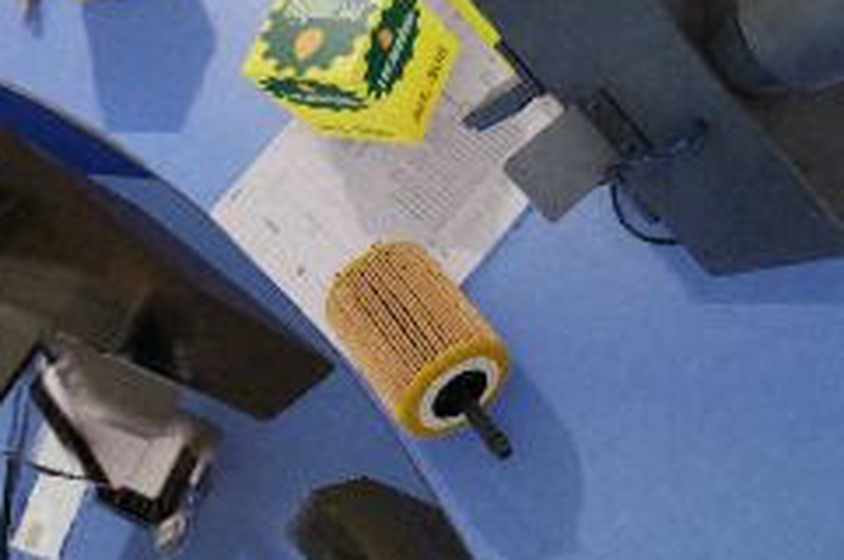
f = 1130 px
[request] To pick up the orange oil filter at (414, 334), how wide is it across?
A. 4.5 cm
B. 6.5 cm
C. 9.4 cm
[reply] B
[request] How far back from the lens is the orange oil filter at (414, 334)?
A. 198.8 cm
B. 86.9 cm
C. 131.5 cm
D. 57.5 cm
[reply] D
